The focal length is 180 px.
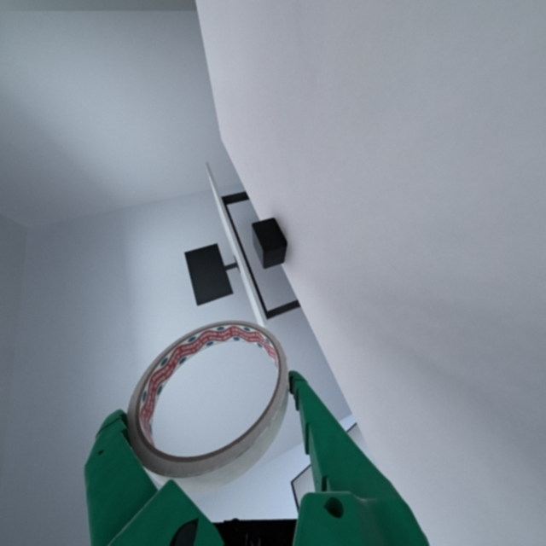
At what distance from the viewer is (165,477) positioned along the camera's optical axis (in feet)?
0.231

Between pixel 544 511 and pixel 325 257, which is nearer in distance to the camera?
pixel 544 511

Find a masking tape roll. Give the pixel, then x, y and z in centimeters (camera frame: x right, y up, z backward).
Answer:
(239, 460), at (-1.4, -8.0, -7.5)

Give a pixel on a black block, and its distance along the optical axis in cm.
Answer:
(273, 246), 19.2 cm

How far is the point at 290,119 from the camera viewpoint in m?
0.118

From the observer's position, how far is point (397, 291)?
0.082 m

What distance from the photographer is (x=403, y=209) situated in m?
0.067

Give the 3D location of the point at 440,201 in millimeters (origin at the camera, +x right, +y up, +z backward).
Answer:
(53, 22, -56)

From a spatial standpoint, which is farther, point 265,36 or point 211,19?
point 211,19

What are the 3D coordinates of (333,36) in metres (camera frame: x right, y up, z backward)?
(0.024, 0.096, -0.072)

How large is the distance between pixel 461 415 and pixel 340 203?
0.353ft

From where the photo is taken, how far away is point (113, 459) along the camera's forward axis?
0.065 metres

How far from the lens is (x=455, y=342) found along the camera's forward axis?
0.065 m

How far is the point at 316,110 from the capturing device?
93 mm

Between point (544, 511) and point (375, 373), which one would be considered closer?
point (544, 511)

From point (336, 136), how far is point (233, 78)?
0.199m

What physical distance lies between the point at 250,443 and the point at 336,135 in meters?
0.148

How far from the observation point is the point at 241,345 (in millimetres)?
1902

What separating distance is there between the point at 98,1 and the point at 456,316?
6.370 feet
